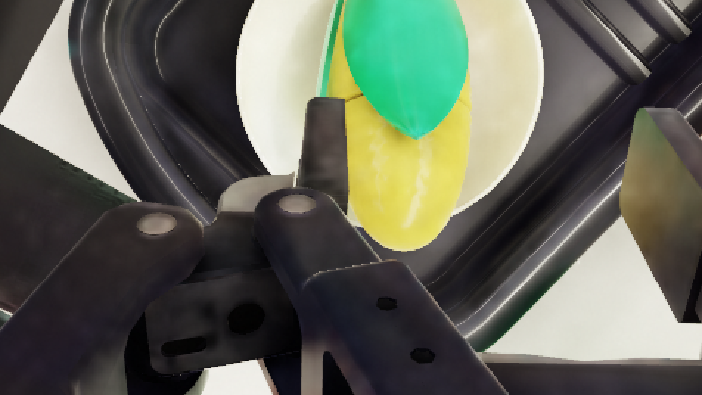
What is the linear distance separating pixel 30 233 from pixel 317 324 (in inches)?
8.12

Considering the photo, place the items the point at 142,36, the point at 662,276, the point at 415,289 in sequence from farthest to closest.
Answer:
the point at 142,36
the point at 662,276
the point at 415,289

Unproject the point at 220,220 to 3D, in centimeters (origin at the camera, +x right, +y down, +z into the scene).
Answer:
(-1.8, 0.3, 13.0)

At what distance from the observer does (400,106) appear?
0.733 feet

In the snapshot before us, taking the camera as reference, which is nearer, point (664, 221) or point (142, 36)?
point (664, 221)

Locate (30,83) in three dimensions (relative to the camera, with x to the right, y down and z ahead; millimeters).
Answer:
(-98, -35, 278)

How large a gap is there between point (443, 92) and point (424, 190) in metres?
0.025

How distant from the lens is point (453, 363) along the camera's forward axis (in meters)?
0.090

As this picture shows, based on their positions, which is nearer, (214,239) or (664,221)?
(214,239)

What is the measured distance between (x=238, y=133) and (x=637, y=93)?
0.397 ft

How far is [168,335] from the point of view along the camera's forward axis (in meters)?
0.119

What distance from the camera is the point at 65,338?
0.317 ft

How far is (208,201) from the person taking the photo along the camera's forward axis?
0.858ft

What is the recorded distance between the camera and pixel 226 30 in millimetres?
277

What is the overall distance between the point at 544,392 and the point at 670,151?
6.7 cm

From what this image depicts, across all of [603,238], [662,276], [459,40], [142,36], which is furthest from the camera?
[603,238]

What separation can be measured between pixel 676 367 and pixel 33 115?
226mm

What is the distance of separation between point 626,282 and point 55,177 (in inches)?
7.13

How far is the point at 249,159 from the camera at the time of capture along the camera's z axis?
0.282m

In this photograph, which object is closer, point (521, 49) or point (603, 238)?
point (521, 49)

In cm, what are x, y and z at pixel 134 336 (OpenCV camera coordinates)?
(-2.8, 1.8, 12.0)

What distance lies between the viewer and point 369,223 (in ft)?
0.763

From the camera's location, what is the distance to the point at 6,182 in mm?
282
